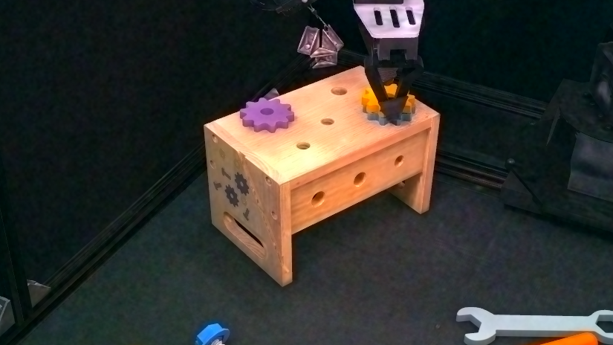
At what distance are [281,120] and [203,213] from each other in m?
0.16

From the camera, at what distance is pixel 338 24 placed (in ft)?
4.24

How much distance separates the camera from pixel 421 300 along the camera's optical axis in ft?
3.02

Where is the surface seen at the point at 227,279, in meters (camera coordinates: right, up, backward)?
(-0.078, -0.106, -0.942)

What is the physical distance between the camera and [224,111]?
115.6cm

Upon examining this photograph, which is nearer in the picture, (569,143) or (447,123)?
(569,143)

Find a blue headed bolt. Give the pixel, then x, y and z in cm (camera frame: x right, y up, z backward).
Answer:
(215, 340), at (-8.1, -15.0, -84.3)

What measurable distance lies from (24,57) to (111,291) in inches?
9.88

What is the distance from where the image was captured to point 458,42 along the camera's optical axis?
1254mm

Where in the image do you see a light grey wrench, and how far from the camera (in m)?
(509, 326), 0.878 m

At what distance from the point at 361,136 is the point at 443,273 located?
6.49 inches

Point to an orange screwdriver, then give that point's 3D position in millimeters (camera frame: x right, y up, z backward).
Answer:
(579, 344), at (249, -157, -848)

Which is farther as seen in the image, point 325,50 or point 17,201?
point 325,50

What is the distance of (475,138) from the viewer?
45.60 inches

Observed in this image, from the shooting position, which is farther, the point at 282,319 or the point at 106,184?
the point at 106,184

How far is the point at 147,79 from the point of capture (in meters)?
0.97

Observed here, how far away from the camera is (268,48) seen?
120.4 centimetres

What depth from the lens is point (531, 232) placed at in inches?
39.68

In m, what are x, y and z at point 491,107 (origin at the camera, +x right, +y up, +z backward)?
(0.241, 0.085, -1.214)

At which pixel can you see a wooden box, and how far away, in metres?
(342, 137), 0.922 metres

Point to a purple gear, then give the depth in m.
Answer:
(267,112), 0.951 m

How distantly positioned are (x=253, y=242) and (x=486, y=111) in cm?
40.7
